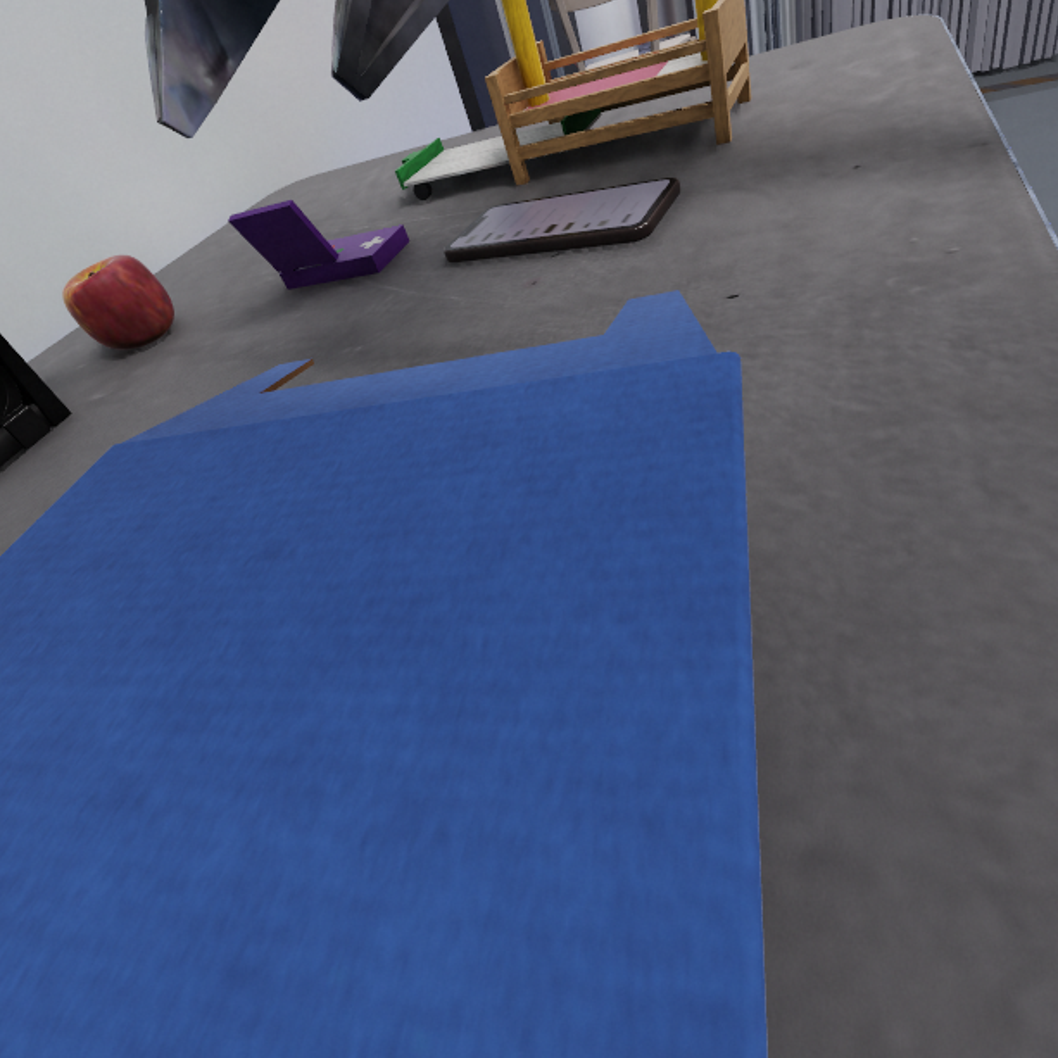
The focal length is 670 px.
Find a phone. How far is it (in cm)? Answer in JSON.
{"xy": [625, 225], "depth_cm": 40.6}
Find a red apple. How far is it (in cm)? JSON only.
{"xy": [125, 316], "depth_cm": 51.8}
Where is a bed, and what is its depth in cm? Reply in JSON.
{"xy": [632, 78], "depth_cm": 52.9}
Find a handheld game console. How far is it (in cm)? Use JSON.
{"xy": [363, 256], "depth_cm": 50.3}
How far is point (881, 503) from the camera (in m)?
0.203
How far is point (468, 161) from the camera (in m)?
0.606
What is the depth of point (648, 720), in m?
0.101
